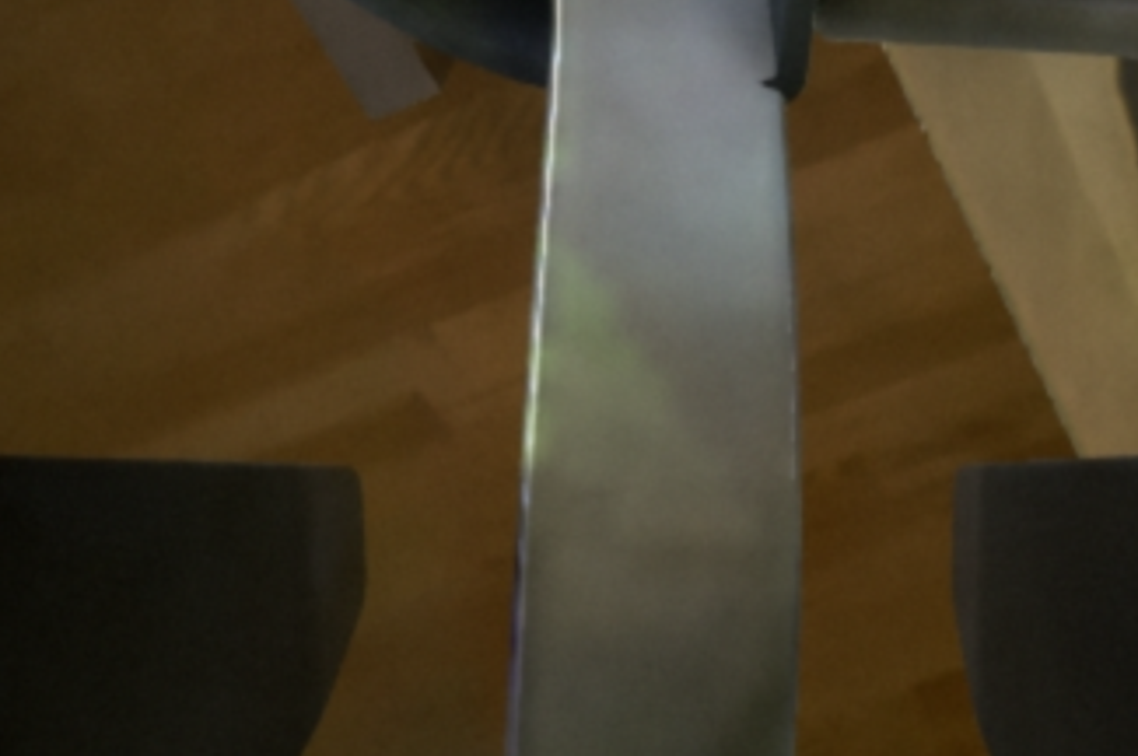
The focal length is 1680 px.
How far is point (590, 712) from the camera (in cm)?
12.1
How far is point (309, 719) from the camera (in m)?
0.11
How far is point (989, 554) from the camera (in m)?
0.11
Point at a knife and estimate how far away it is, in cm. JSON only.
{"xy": [642, 29], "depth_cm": 13.1}
